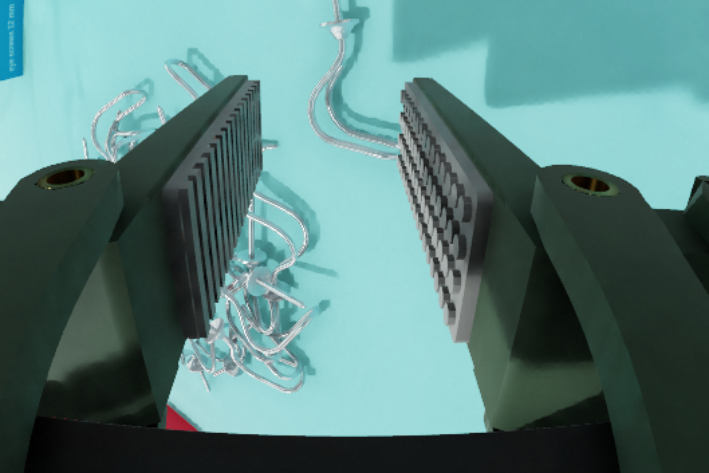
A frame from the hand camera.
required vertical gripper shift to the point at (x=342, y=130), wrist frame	down by 1.7 centimeters
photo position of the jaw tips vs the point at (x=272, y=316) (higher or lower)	higher
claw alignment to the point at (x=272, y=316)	left by 2.5 centimeters, down by 9.9 centimeters
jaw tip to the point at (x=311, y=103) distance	5.0 centimeters
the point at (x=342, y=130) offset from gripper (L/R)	right by 0.4 centimeters
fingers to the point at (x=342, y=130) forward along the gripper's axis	5.5 centimeters
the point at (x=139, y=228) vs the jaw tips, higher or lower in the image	lower
